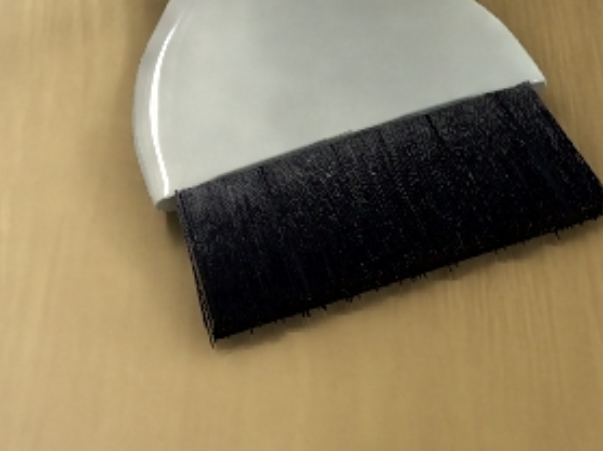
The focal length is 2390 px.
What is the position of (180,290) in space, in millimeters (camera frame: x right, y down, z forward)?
(-41, 22, 812)

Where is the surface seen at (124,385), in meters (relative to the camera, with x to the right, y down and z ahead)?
(-0.058, 0.052, 0.781)

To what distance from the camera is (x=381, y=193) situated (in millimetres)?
816

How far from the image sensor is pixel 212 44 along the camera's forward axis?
0.862 m

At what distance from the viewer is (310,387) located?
2.541 ft

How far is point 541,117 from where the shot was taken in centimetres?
83.6

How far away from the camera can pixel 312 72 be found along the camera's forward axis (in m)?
0.850

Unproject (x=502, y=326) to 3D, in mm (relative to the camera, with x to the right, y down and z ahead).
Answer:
(66, 33, 788)

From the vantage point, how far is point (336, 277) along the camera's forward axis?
795mm

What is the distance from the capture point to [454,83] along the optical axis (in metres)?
0.845

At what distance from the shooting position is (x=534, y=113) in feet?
2.747

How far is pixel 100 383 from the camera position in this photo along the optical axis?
78.3 centimetres
